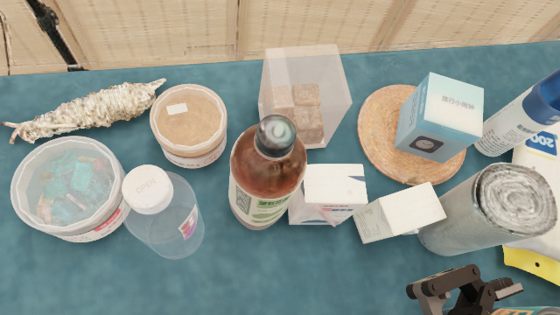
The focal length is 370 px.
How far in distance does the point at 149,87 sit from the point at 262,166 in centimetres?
24.4

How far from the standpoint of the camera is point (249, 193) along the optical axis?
11.99 inches

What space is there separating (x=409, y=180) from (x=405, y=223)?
0.119 metres

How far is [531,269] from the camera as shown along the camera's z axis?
0.441 metres

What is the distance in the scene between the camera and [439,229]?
40.2cm

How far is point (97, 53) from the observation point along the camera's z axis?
116.8 cm

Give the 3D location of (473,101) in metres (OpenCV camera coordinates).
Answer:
(0.229, -0.066, 0.432)

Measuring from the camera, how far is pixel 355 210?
37.5 centimetres

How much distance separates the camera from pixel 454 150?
1.490 feet

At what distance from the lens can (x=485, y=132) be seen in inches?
19.27

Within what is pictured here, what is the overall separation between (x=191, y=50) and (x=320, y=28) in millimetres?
430

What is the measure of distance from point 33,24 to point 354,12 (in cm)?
91.5

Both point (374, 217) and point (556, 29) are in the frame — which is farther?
point (556, 29)

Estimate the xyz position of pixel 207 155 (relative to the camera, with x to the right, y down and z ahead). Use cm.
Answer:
(-8.4, -0.3, 42.4)

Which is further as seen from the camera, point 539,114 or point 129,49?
point 129,49

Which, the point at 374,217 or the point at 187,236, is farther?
the point at 374,217

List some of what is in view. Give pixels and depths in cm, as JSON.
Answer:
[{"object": "light blue box", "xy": [430, 126], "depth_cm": 42.3}, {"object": "round woven mat", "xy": [383, 108], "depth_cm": 51.3}, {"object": "brown bottle", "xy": [255, 187], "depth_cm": 29.2}, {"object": "small white box", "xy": [380, 217], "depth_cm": 38.3}]

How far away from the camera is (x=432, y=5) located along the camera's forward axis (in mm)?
1075
